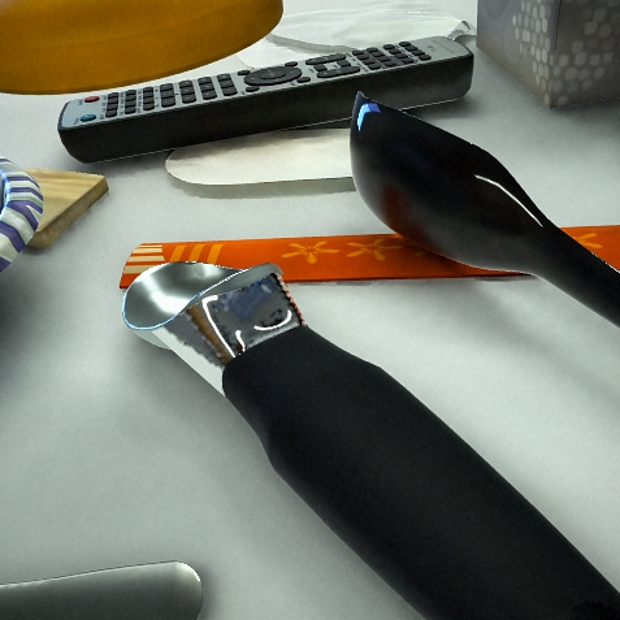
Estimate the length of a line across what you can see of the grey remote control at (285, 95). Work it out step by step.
Actual span ≈ 20.0 cm
Endpoints: (59, 135), (474, 63)
Span in pixels = √((474 − 59)² + (135 − 63)²) = 421 px
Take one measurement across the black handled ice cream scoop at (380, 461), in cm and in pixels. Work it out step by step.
Actual span ≈ 3.3 cm
Endpoints: (324, 522), (430, 410)
Span in pixels = √((430 − 324)² + (522 − 410)²) = 154 px
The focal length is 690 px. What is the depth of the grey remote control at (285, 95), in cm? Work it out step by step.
Distance from the camera = focal length × actual span / span in pixels = 690 × 20.0 / 421 = 32.8 cm
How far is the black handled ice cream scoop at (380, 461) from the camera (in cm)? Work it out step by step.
Distance from the camera = focal length × actual span / span in pixels = 690 × 3.3 / 154 = 14.8 cm
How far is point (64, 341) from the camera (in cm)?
22.2
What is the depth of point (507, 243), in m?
0.200
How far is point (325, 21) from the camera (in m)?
0.460
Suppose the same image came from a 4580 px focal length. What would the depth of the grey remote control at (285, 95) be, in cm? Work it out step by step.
Distance from the camera = focal length × actual span / span in pixels = 4580 × 20.0 / 421 = 217.6 cm
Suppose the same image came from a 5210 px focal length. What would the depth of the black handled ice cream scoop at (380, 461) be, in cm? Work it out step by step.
Distance from the camera = focal length × actual span / span in pixels = 5210 × 3.3 / 154 = 111.6 cm
